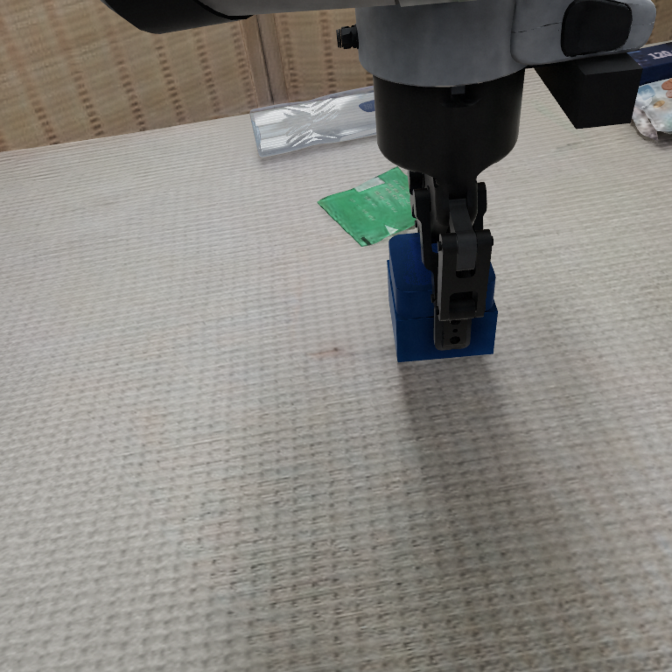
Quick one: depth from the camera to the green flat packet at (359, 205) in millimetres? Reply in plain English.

Roughly 624 mm.

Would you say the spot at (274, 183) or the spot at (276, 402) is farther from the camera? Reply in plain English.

the spot at (274, 183)

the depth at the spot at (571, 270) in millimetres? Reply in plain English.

That's 521 mm.

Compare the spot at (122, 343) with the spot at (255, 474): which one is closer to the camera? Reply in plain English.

That would be the spot at (255, 474).

